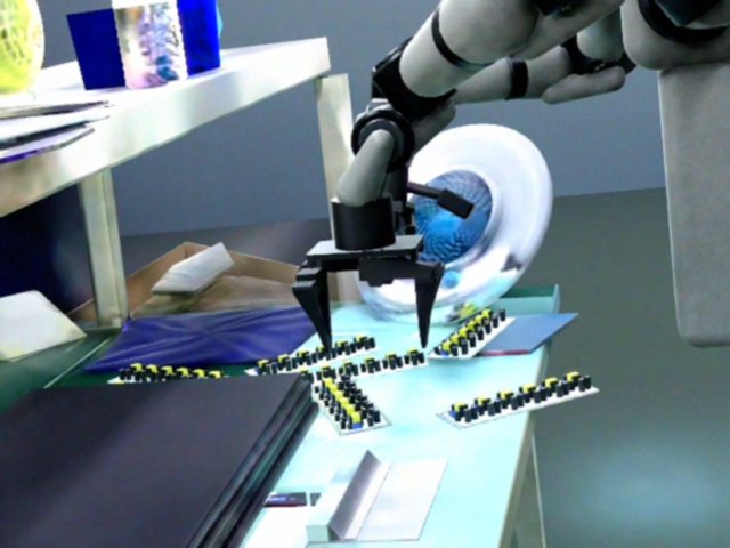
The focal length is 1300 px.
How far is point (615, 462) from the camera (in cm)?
325.3
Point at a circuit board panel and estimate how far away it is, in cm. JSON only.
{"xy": [471, 344], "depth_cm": 174.5}
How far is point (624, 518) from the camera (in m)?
2.934
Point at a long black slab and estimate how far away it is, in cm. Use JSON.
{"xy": [257, 467], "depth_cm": 133.7}
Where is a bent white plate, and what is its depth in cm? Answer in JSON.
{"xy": [400, 496], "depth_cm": 130.7}
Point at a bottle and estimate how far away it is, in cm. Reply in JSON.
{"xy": [157, 31], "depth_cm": 139.9}
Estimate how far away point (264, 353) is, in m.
1.872
